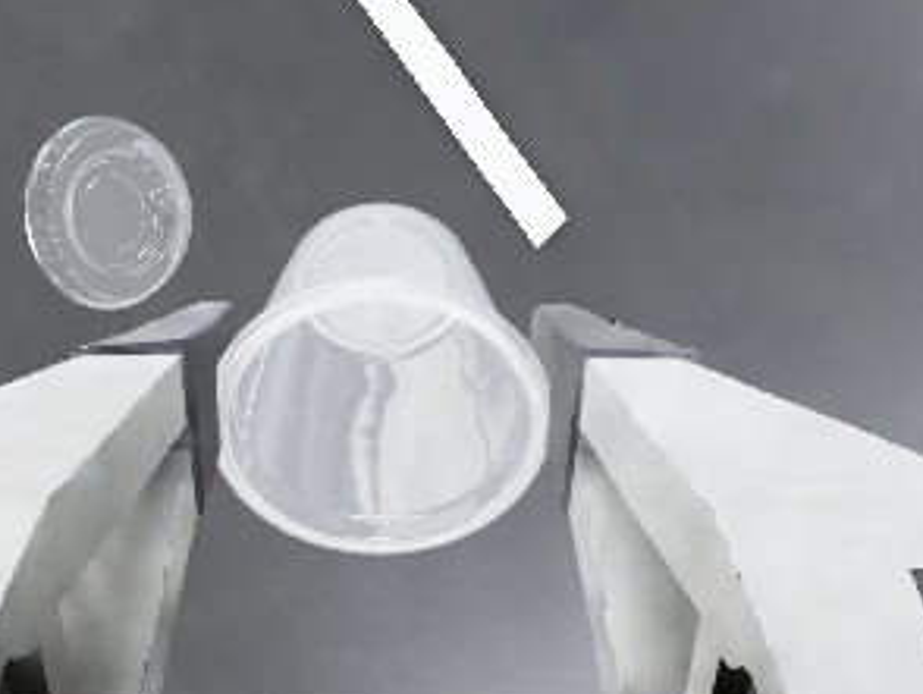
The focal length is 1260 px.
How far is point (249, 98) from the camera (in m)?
0.30
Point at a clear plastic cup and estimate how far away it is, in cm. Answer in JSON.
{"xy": [412, 378], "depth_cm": 19.0}
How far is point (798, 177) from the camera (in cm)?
25.2
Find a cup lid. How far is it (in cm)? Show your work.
Location: (83, 215)
Edge pixels: (108, 116), (108, 306)
Size in the image = 306 - 116 = 190 px
Actual size: about 4.7 cm
Distance from the camera = focal length * actual size / size in the image = 1260 * 4.7 / 190 = 31.2 cm
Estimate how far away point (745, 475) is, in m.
0.10
